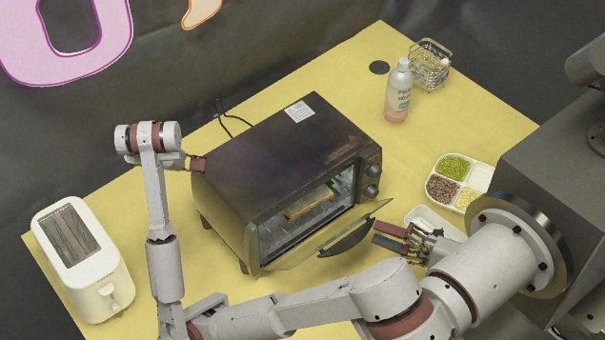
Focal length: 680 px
1. which is nearer, the black toaster oven at (305, 151) or pixel (566, 294)
Pixel (566, 294).
2. Depth of the silver wire basket at (426, 79) from the viewer? Use cm.
191 cm.
3. distance from camera to pixel (517, 191)? Use cm.
95 cm.
4. If I'm looking through this camera, how far away is the white toaster at (95, 270)? Use cm.
133 cm.
5. Tell me which of pixel (259, 190) and pixel (379, 306) sits nearer to the lens.
Pixel (379, 306).
6. Work out whether pixel (542, 129) or pixel (215, 267) is the more distant one.
Pixel (215, 267).
